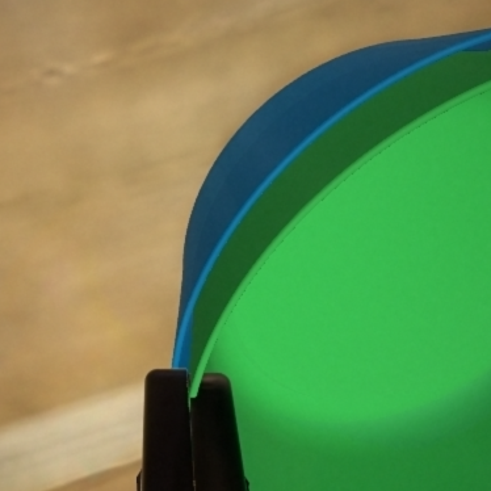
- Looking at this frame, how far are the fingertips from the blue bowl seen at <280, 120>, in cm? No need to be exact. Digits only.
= 5
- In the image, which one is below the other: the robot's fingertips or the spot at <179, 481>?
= the spot at <179, 481>
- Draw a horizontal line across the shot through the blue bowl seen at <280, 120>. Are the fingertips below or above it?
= below
